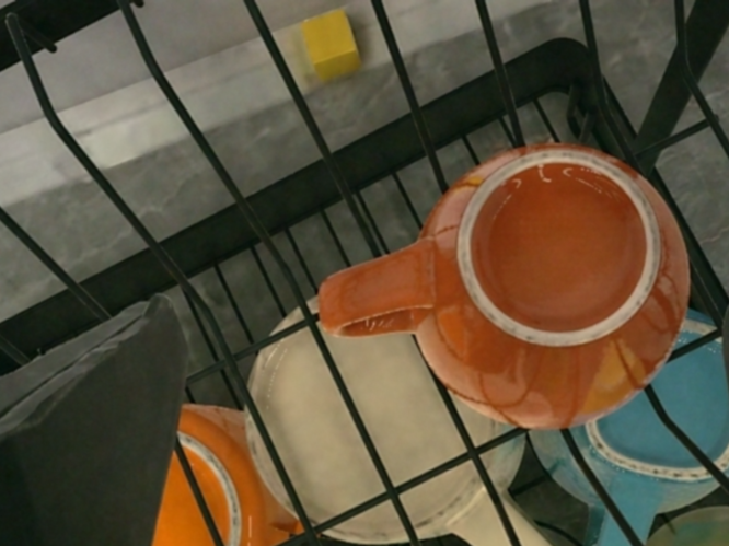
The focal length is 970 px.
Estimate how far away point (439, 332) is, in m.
0.205
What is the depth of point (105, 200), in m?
0.464
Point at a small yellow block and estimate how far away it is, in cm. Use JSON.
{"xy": [323, 39], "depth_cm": 44.1}
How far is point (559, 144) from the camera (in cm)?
19.7
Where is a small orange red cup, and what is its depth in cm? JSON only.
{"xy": [557, 236], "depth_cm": 18.5}
